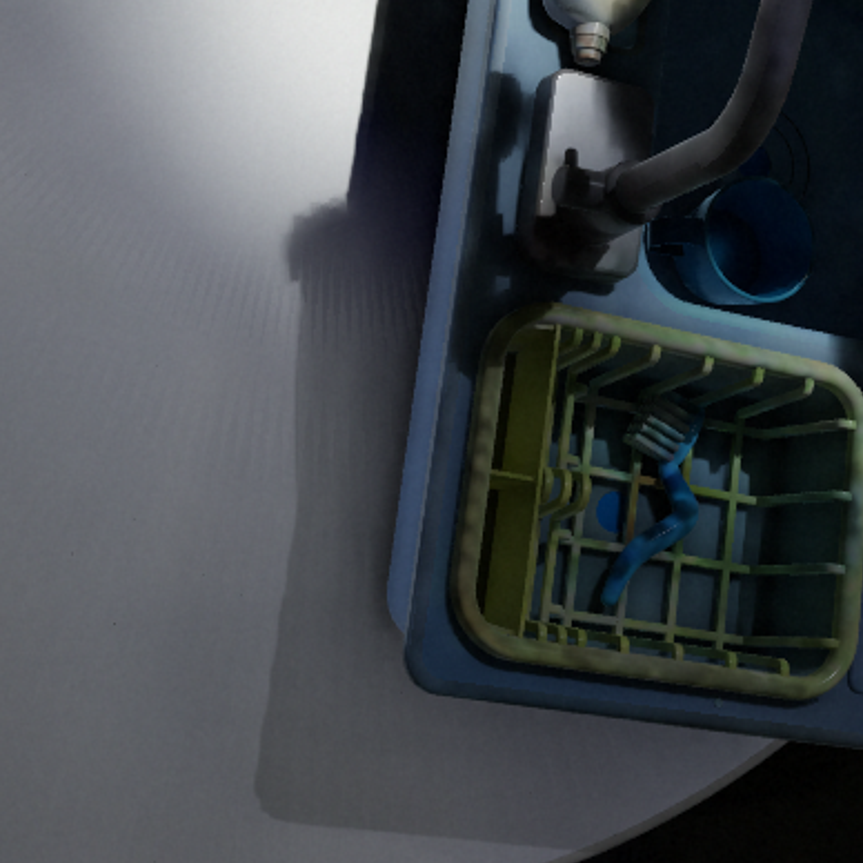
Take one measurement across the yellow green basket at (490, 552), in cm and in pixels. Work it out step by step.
True size ≈ 14.1 cm
Edge pixels: (644, 677), (691, 333)
Size in pixels = √((691 - 644)² + (677 - 333)²) = 347 px
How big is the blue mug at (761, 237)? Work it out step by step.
True size ≈ 6.5 cm
Edge pixels: (680, 277), (809, 215)
Size in pixels = √((809 - 680)² + (277 - 215)²) = 143 px
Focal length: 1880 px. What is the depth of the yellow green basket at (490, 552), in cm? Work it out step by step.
Distance from the camera = focal length × true size / size in pixels = 1880 × 14.1 / 347 = 76.4 cm
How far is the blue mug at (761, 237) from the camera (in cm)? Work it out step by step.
Distance from the camera = focal length × true size / size in pixels = 1880 × 6.5 / 143 = 85.5 cm
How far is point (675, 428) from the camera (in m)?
0.830
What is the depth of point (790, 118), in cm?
91.2
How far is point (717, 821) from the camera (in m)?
1.997
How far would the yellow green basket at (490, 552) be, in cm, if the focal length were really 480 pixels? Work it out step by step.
Distance from the camera = focal length × true size / size in pixels = 480 × 14.1 / 347 = 19.5 cm
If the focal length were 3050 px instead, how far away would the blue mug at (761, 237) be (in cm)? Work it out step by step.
Distance from the camera = focal length × true size / size in pixels = 3050 × 6.5 / 143 = 138.6 cm
